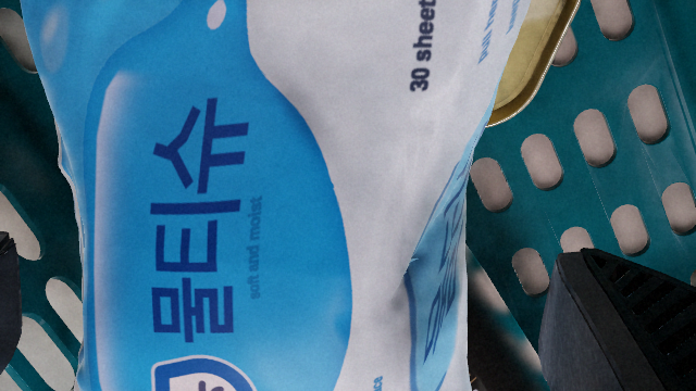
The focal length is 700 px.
### Which object, the point at (51, 204) or the point at (635, 333), has more distance to the camera?
The point at (51, 204)

### Estimate the extra distance from the camera to the point at (538, 125) compared with the point at (567, 12).
8.2 cm

### Camera-to-point at (438, 339) range?
12.9 cm

### I want to know how far the point at (671, 253) is from the camera.
24.6 cm

### Tell me the distance from the camera to the point at (645, 364).
9.4 cm

### What's the 3D distance the point at (567, 12) to the point at (645, 364)?
7.9 cm

### Any idea how far the point at (438, 339) is from the point at (51, 204)?
14.4 cm

### how far the point at (635, 333) from the point at (671, 253)
16.2 cm

